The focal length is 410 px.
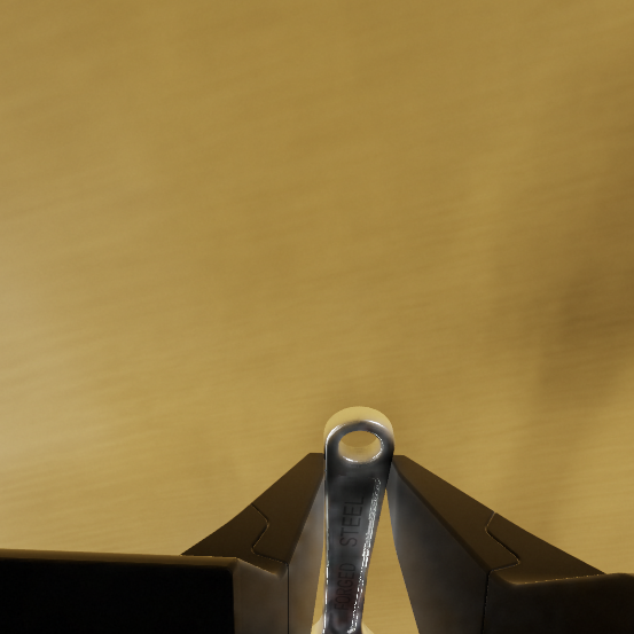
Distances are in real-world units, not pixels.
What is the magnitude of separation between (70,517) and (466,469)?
0.516 ft

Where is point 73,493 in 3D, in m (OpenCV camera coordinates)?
(-0.096, 0.069, 0.155)

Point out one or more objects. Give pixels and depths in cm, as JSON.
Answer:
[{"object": "silver spanner", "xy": [346, 464], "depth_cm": 9.6}]

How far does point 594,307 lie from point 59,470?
0.187 metres

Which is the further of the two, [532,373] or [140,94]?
[532,373]

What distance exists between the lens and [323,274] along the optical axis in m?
0.113

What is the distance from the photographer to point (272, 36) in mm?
90

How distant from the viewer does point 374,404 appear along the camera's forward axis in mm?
131

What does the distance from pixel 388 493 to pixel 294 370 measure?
0.149 ft

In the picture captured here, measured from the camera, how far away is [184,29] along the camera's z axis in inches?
3.53

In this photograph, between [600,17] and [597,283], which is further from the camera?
[597,283]

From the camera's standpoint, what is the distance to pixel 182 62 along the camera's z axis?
0.092m

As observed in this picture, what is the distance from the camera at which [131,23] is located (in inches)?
3.52

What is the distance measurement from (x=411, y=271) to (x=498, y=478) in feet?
0.282

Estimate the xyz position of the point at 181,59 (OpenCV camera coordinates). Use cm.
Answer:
(-3.0, -5.7, 9.2)

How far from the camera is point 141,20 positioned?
0.089m

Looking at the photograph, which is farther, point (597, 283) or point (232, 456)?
point (232, 456)

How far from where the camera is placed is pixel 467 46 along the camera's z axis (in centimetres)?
9.0
